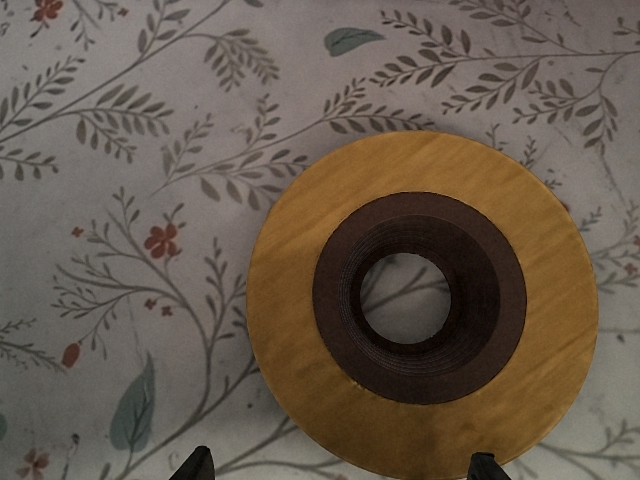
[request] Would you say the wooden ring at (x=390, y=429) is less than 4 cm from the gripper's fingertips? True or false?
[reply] True
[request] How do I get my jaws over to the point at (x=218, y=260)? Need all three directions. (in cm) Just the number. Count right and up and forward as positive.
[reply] (-4.4, 1.4, 7.4)
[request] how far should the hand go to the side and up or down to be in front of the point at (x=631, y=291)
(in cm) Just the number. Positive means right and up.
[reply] (9.9, 0.9)
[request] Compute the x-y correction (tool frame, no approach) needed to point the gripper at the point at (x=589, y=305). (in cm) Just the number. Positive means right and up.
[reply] (6.9, 2.0)
